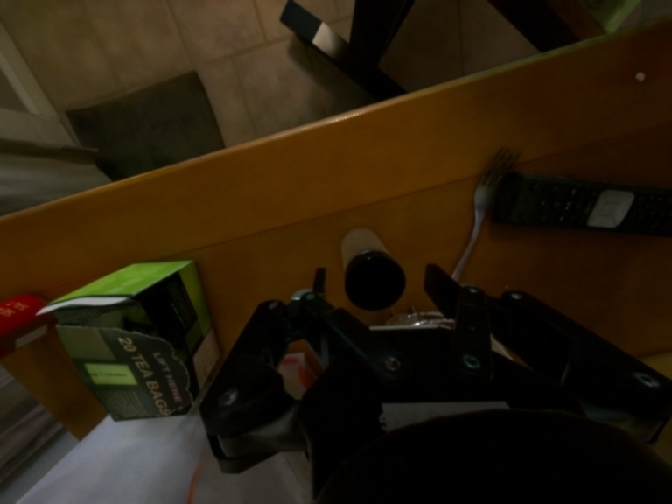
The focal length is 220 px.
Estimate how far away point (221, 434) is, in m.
0.064
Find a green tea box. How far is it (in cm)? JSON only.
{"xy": [132, 342], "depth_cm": 17.0}
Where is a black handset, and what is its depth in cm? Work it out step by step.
Pixel: (598, 207)
Edges: (581, 230), (585, 180)
Size in pixels = sqrt((585 - 581)^2 + (230 - 180)^2) = 50 px
Real size ≈ 5.0 cm
Depth = focal length * real size / size in pixels = 220 * 5.0 / 50 = 22.0 cm
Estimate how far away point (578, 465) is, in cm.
3.0
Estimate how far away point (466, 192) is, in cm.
23.1
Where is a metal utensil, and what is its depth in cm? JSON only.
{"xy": [483, 196], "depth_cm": 23.0}
